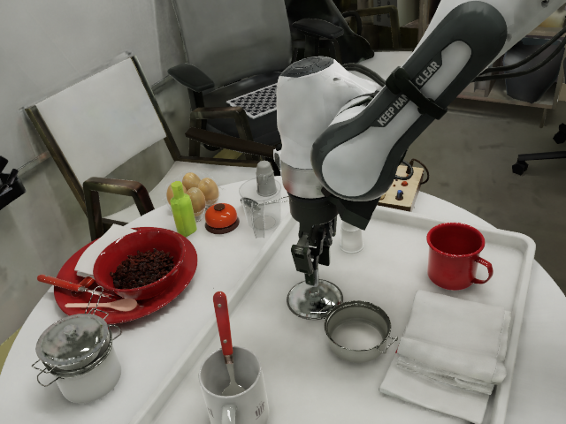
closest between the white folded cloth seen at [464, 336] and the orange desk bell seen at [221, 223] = The white folded cloth
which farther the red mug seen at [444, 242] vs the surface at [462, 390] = The red mug seen at [444, 242]
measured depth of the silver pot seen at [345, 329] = 34 inches
